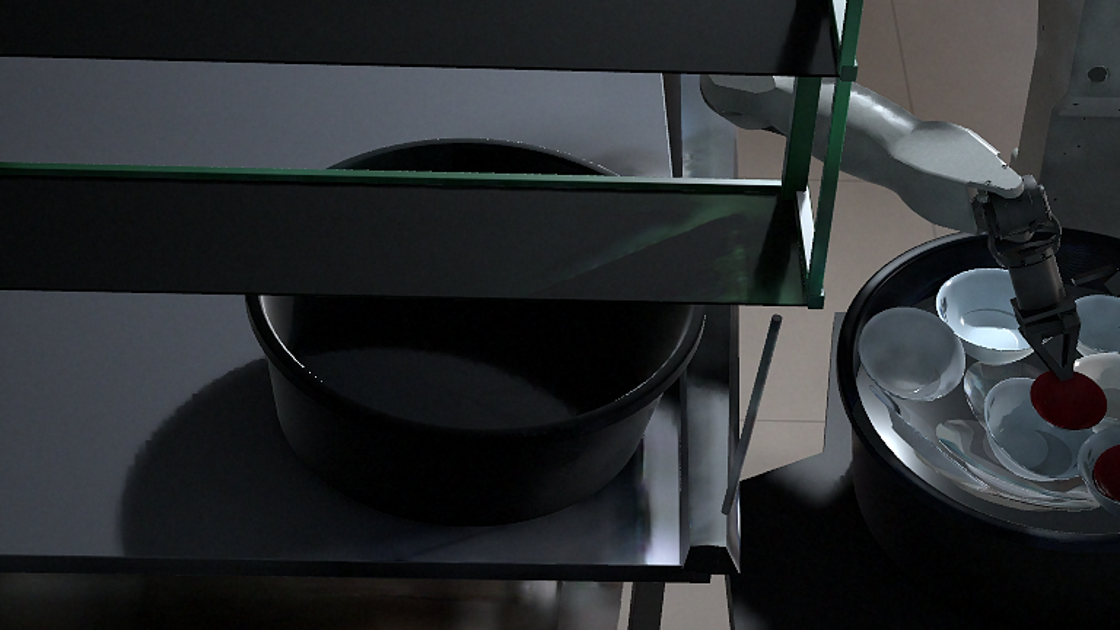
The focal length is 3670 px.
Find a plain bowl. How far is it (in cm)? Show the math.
Pixel: (901, 362)
Edges: (859, 354), (963, 354)
Size in the image = 963 − 859 = 104 px
Real size ≈ 13.4 cm
Distance from the camera = focal length × real size / size in the image = 3670 × 13.4 / 104 = 472.9 cm
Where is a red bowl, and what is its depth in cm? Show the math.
Pixel: (1087, 410)
Edges: (1031, 401), (1106, 401)
Size in the image = 1106 − 1031 = 75 px
Real size ≈ 9.2 cm
Distance from the camera = focal length × real size / size in the image = 3670 × 9.2 / 75 = 450.2 cm
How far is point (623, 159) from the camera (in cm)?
489.4
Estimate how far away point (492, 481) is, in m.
4.271
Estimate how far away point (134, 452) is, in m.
4.408
